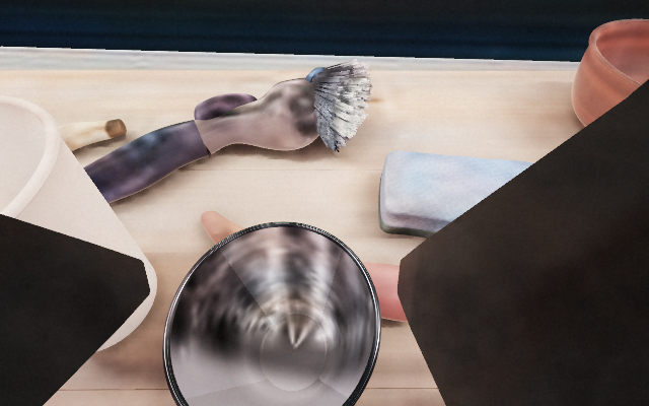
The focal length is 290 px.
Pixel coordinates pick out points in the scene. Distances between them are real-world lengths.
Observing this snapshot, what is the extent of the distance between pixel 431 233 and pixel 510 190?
16.2 centimetres

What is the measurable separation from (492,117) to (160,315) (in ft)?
1.027

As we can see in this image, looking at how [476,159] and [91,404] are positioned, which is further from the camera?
[476,159]

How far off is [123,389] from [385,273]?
0.148 meters

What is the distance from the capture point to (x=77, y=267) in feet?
0.201

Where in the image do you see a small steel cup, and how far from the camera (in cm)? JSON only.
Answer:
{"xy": [225, 336], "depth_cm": 12.3}

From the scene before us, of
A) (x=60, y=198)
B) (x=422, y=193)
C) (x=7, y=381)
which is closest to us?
(x=7, y=381)

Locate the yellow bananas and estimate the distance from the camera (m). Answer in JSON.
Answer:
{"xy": [81, 130], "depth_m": 0.237}

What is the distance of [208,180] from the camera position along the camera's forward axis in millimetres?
227

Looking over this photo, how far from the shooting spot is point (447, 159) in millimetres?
204

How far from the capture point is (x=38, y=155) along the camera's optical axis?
0.416 ft

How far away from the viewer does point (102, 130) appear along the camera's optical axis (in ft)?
0.789

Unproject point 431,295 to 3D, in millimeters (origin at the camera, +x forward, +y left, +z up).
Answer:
(60, -22, -19)

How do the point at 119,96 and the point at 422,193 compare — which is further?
the point at 119,96

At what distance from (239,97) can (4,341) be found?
21.4 cm

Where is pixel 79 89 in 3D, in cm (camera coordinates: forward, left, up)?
(29.8, 25.5, 11.8)

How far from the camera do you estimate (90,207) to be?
111mm

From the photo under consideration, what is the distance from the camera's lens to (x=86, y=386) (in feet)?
0.483

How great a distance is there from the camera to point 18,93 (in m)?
0.294
